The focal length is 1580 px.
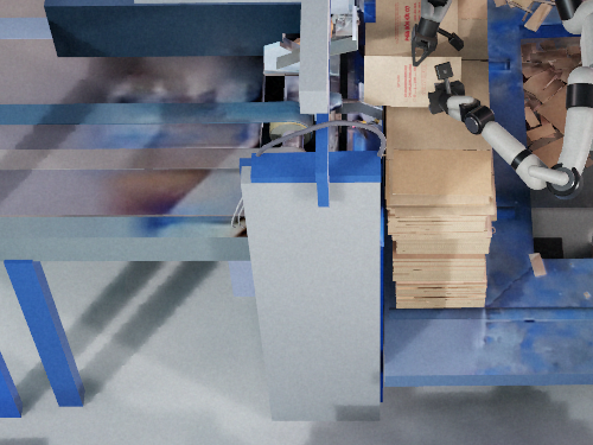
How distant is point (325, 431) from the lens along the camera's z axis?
16.672 feet

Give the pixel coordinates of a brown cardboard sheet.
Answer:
(415, 199)

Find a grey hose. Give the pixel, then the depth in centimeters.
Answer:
[321, 126], 387.9 centimeters

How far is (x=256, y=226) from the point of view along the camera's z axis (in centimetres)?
414.0

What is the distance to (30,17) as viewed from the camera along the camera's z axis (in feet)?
15.62

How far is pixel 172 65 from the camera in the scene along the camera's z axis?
182.44 inches

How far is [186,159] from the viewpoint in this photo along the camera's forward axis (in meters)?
4.44

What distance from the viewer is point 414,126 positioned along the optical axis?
446.4 cm

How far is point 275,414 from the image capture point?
199.70 inches

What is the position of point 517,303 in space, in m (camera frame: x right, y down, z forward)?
(0.687, 0.250, 4.896)

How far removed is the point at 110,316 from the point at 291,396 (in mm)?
761

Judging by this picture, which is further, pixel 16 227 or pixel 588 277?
pixel 588 277

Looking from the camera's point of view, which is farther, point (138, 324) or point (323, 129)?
point (138, 324)

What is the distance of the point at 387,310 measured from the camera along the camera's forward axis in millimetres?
4903

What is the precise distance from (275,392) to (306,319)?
18.58 inches

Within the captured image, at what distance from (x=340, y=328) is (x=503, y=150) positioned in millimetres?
793

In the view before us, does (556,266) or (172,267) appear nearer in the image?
(556,266)

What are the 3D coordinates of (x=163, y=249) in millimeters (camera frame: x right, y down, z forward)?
(-368, 75, 4368)

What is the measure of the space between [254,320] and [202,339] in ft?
0.61
